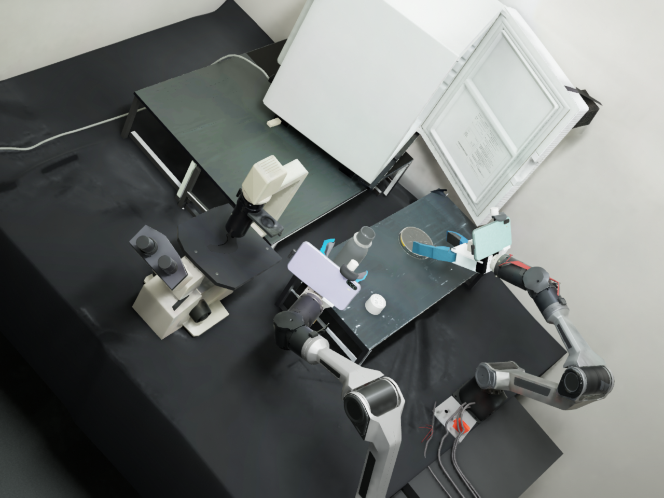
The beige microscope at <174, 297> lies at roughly 186 cm from the camera.
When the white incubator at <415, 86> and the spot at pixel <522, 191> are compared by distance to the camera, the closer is the white incubator at <415, 86>.
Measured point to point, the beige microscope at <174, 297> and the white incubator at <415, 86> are 71 cm apart.
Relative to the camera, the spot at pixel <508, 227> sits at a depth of 205 cm.
